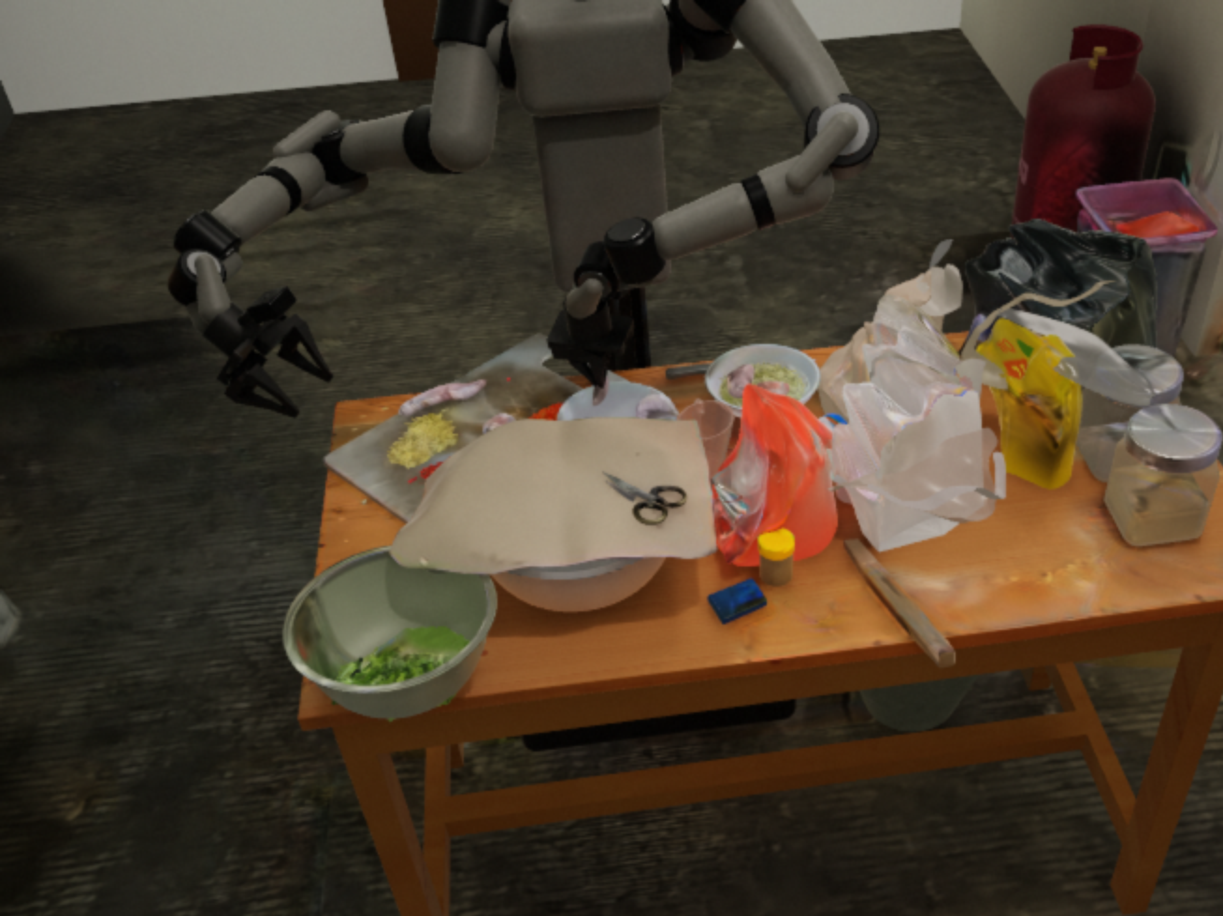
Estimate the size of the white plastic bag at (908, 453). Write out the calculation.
Real size ≈ 23.2 cm
Endpoints: (875, 364), (940, 536)
Size in pixels = √((940 - 875)² + (536 - 364)²) = 184 px
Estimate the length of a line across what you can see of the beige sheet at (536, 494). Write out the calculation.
Real size ≈ 35.4 cm
Endpoints: (420, 503), (710, 481)
Size in pixels = √((710 - 420)² + (503 - 481)²) = 291 px
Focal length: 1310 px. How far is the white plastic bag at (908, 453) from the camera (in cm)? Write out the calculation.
Distance from the camera = focal length × real size / size in pixels = 1310 × 23.2 / 184 = 165.2 cm
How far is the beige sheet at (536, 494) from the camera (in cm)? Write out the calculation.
Distance from the camera = focal length × real size / size in pixels = 1310 × 35.4 / 291 = 159.4 cm
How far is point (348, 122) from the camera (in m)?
1.83
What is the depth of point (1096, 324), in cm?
173.1
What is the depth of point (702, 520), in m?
1.55
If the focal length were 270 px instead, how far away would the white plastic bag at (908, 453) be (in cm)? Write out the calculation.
Distance from the camera = focal length × real size / size in pixels = 270 × 23.2 / 184 = 34.0 cm
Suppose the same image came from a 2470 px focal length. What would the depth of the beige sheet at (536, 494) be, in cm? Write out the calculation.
Distance from the camera = focal length × real size / size in pixels = 2470 × 35.4 / 291 = 300.5 cm
